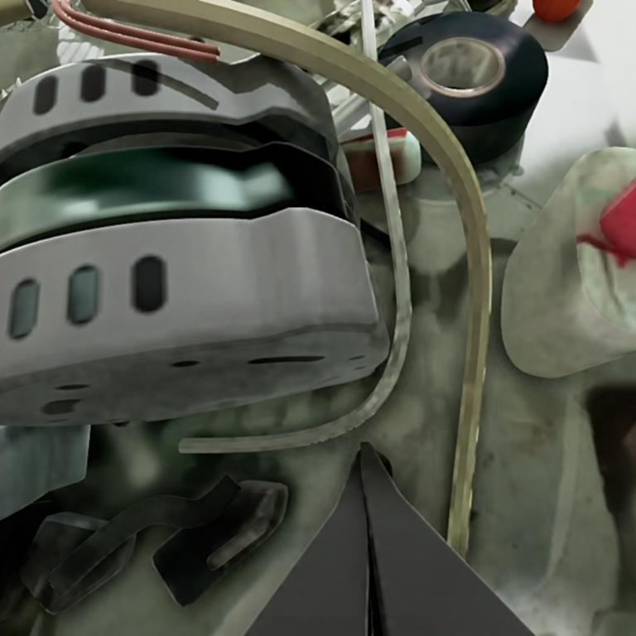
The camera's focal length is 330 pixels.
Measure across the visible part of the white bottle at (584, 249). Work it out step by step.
Real size ≈ 4.9 cm
Edges: (562, 181), (619, 358)
Size in pixels = √((619 - 562)² + (358 - 181)²) = 186 px
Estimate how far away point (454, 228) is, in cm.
14.5
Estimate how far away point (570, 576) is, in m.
0.101
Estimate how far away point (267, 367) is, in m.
0.065
